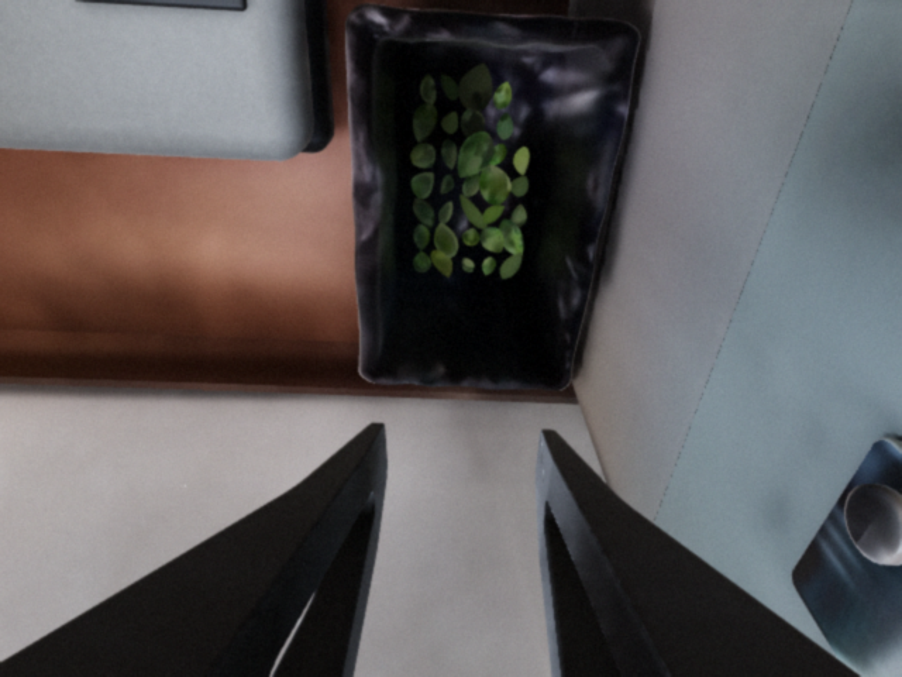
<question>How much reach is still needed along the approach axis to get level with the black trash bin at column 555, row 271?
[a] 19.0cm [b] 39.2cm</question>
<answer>[b] 39.2cm</answer>
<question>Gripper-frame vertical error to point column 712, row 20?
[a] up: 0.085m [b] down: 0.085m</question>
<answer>[a] up: 0.085m</answer>
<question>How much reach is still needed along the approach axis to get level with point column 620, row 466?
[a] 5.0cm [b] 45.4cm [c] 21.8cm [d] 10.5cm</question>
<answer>[c] 21.8cm</answer>
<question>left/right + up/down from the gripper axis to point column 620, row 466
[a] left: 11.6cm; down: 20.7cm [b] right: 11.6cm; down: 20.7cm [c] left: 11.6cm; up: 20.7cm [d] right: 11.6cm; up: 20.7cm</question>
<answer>[b] right: 11.6cm; down: 20.7cm</answer>
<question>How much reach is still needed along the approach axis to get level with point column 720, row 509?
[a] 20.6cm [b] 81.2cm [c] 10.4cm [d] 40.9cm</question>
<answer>[c] 10.4cm</answer>
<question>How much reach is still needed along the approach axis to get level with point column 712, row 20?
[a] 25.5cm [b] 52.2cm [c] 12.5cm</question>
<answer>[a] 25.5cm</answer>
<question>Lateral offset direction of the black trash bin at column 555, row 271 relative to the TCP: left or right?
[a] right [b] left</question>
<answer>[a] right</answer>
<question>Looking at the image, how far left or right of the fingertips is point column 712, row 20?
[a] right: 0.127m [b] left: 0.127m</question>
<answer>[a] right: 0.127m</answer>
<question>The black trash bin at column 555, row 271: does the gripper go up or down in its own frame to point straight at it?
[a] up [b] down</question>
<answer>[b] down</answer>
